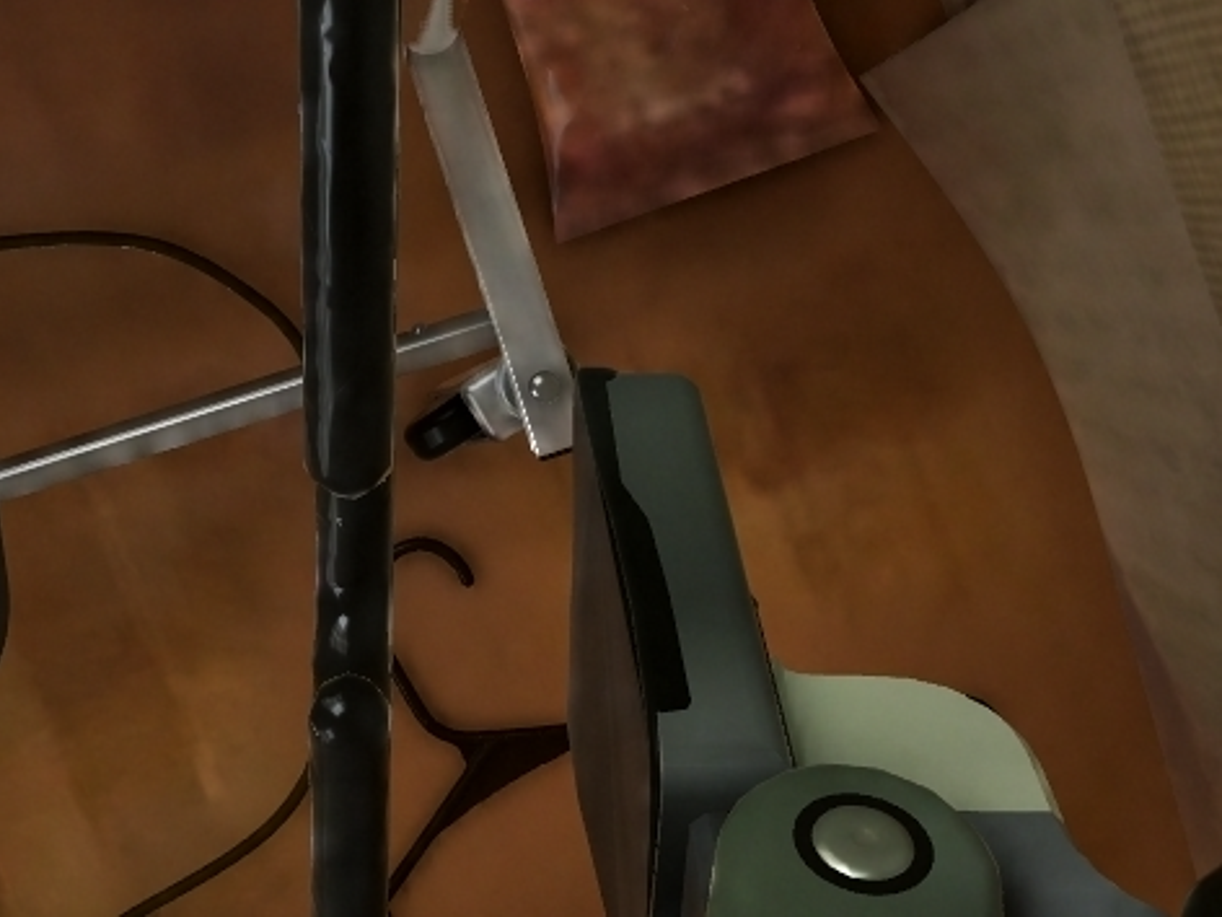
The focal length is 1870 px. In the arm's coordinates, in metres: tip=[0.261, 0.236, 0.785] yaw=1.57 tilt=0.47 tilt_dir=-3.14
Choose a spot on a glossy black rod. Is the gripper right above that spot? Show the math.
Glossy black rod: at (355, 358)
Where the gripper would land: (379, 266)
Offset right in the picture ≈ 0.005 m
Offset up in the picture ≈ 0.008 m (measured in the arm's xy plane; from this camera angle, the point appears below the landing spot)
Picture right, in the arm's axes = (cos(yaw), sin(yaw)) = (cos(1.57), sin(1.57)) = (0.001, 1.000)
Picture up, in the arm's axes = (-sin(yaw), cos(yaw)) = (-1.000, 0.001)
Move = offset right × picture right + offset up × picture up = 0.005 × (0.001, 1.000) + 0.008 × (-1.000, 0.001) = (-0.008, 0.005) m
Goal = tip + move = (0.261, 0.236) + (-0.008, 0.005) = (0.253, 0.241) m
Distance to move = √((-0.008)² + 0.005²) = 0.009 m
Lined up (within 0.02 m)? 0.009 < 0.02, so yes
